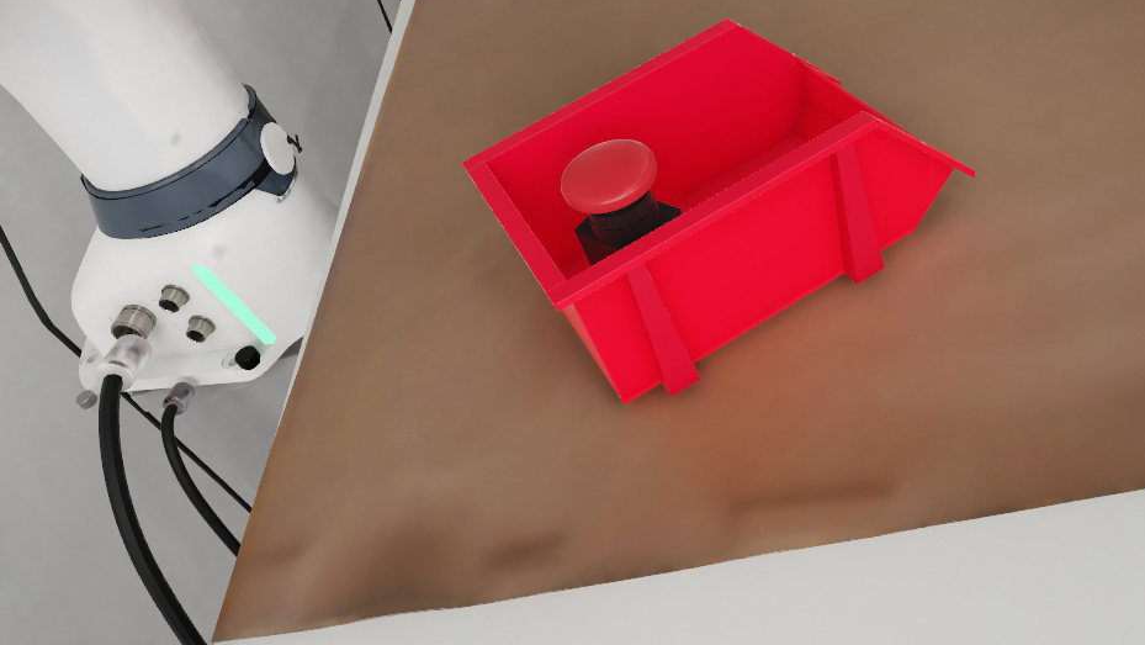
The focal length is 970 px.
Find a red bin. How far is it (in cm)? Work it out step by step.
Location: (715, 101)
Edge pixels: (652, 59), (798, 300)
Span in pixels = √((798 - 652)² + (300 - 59)²) = 282 px
Real span ≈ 12.5 cm
Depth = focal length · real span / span in pixels = 970 · 12.5 / 282 = 43.0 cm
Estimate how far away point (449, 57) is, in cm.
66.3
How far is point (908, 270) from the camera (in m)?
0.404
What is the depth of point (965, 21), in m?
0.516
